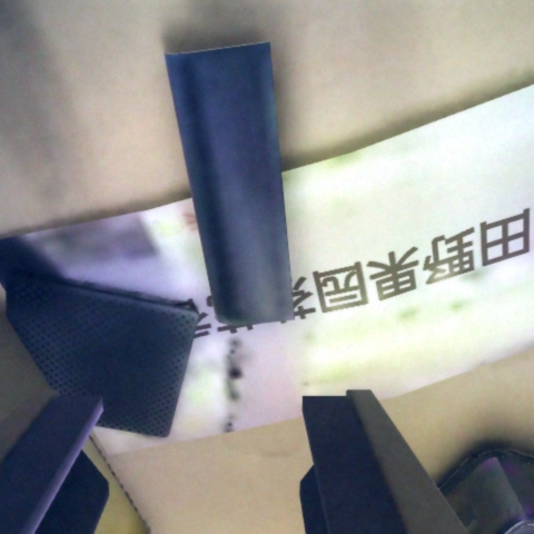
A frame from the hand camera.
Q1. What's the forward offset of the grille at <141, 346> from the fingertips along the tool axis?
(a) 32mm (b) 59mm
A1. b

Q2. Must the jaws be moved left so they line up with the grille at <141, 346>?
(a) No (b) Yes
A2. b

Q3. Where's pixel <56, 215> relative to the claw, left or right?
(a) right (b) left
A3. b

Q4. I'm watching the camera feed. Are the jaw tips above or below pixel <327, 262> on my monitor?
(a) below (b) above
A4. a

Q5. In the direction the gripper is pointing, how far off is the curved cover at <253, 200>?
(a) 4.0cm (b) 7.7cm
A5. a

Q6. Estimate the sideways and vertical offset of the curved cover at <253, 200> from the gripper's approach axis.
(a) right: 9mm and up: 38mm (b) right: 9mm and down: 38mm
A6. a

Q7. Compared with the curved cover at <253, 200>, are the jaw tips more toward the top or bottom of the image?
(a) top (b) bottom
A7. b

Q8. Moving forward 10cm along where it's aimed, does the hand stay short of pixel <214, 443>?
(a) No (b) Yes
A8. a

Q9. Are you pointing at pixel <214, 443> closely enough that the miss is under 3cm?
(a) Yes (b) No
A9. b

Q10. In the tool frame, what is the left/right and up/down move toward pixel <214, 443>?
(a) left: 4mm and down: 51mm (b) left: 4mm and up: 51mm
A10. a

